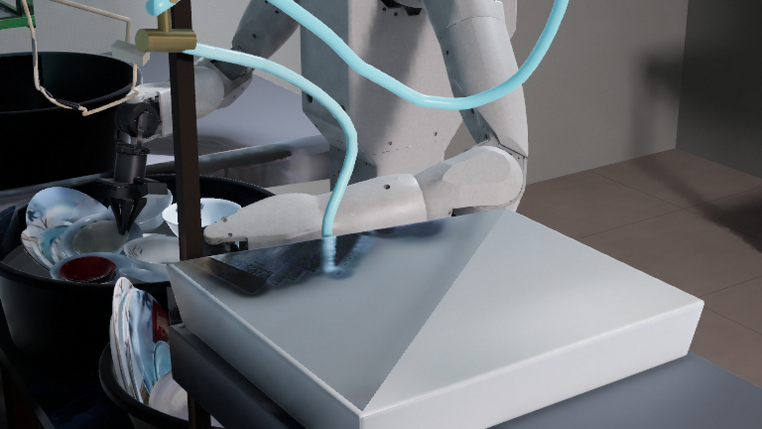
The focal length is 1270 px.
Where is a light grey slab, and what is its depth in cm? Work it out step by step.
Position in the image: (436, 317)
Endpoints: (228, 361), (677, 288)
Span in the image = sqrt((677 - 228)^2 + (361 - 288)^2) = 455 px
Real span ≈ 47.8 cm
Depth = focal length * real span / span in the image = 1270 * 47.8 / 455 = 133.4 cm
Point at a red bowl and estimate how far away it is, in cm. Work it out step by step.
Position in the image: (82, 272)
Endpoints: (59, 273), (113, 264)
Span in the image = sqrt((113 - 59)^2 + (273 - 264)^2) = 55 px
Real span ≈ 9.4 cm
Depth = focal length * real span / span in the image = 1270 * 9.4 / 55 = 217.1 cm
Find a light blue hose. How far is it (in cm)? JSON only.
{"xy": [352, 136], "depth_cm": 151.8}
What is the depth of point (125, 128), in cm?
234.3
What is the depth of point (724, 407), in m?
1.25
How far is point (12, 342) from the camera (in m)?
2.35
